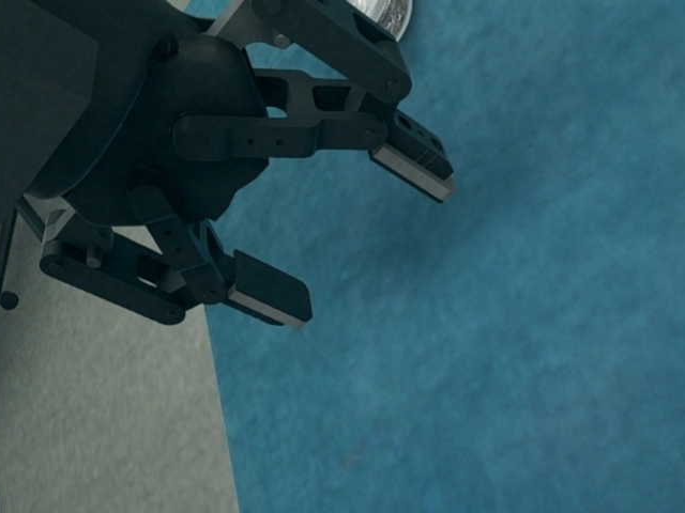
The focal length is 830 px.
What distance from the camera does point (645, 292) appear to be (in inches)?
13.18

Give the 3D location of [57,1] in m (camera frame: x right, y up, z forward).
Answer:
(-0.075, 0.067, 0.217)

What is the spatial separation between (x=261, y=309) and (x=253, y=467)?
6.91 inches

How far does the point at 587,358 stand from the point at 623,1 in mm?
161

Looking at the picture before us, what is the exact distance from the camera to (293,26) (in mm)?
241

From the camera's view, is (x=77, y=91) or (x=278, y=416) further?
(x=278, y=416)

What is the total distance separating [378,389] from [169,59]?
22.5 cm

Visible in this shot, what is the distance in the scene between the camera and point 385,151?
27.9 centimetres

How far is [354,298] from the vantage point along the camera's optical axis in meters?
0.446

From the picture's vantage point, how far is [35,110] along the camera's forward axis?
0.173 metres

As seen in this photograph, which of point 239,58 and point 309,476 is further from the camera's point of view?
point 309,476

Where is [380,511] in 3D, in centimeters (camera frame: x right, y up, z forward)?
(1.8, -12.2, 39.8)

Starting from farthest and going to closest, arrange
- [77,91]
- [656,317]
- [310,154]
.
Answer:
1. [656,317]
2. [310,154]
3. [77,91]

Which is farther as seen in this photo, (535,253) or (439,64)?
(439,64)

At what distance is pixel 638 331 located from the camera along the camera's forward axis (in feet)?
1.092

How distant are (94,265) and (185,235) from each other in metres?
0.038

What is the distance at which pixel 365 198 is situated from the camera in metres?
0.460

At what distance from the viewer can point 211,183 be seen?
0.277 meters

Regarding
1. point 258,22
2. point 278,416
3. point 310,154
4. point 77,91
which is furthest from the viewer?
point 278,416

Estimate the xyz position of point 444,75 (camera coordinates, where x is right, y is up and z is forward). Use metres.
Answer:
(0.054, 0.096, 0.442)

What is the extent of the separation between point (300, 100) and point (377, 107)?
0.99 inches

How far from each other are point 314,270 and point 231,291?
6.26 inches

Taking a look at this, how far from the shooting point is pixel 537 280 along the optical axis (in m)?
0.370
